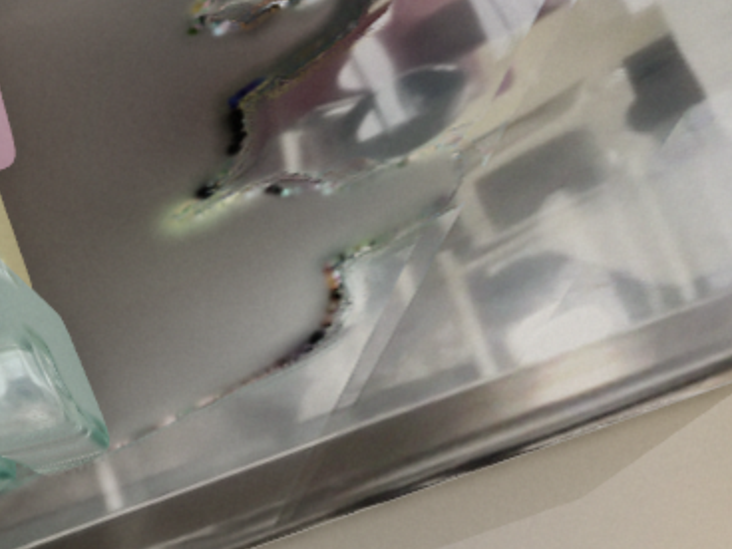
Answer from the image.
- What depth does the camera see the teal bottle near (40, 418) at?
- It's about 29.2 centimetres away.
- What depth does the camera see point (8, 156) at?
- It's about 38.5 centimetres away.
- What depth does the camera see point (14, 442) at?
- It's about 29.8 centimetres away.
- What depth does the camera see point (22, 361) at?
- It's about 28.8 centimetres away.
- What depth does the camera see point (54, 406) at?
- It's about 29.6 centimetres away.
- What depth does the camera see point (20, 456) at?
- It's about 31.2 centimetres away.
